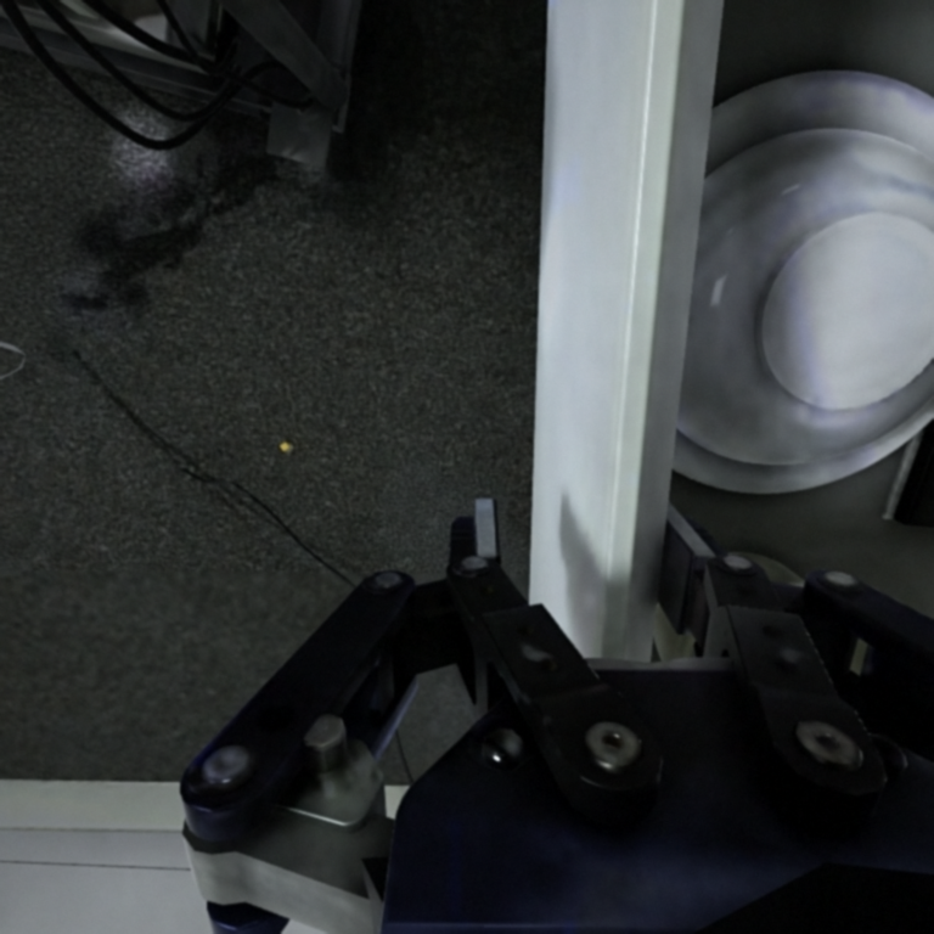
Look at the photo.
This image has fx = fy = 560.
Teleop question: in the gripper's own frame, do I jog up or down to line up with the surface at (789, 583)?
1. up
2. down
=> 2
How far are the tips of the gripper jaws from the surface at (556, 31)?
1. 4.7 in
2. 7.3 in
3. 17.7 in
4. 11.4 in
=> 2
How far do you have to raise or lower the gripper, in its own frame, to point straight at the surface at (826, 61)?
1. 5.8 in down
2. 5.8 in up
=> 2
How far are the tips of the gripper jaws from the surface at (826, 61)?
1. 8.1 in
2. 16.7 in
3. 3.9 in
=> 1
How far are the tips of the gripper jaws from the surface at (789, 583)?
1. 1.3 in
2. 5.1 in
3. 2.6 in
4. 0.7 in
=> 2
